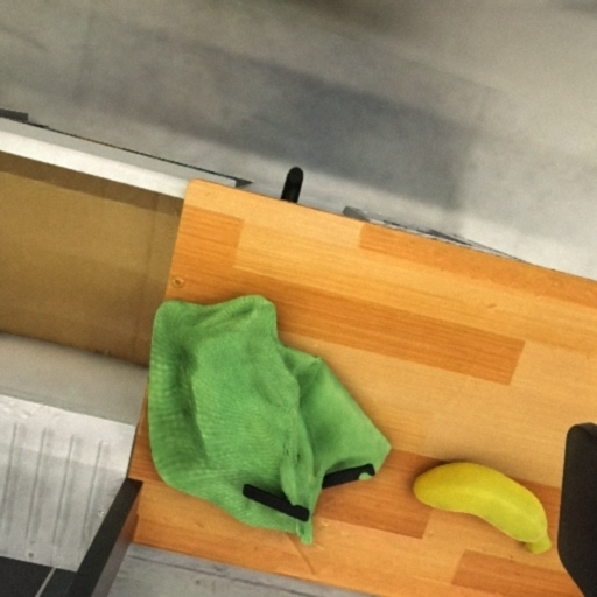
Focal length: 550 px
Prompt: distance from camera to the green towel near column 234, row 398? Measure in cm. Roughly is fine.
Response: 32 cm

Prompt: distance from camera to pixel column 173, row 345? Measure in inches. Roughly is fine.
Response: 13 in

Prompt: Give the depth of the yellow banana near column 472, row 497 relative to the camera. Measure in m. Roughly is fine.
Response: 0.33 m

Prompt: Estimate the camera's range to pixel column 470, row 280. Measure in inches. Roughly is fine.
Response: 13 in

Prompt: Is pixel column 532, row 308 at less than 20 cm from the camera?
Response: no

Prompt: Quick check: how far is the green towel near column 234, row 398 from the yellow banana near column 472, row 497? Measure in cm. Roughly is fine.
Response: 16 cm

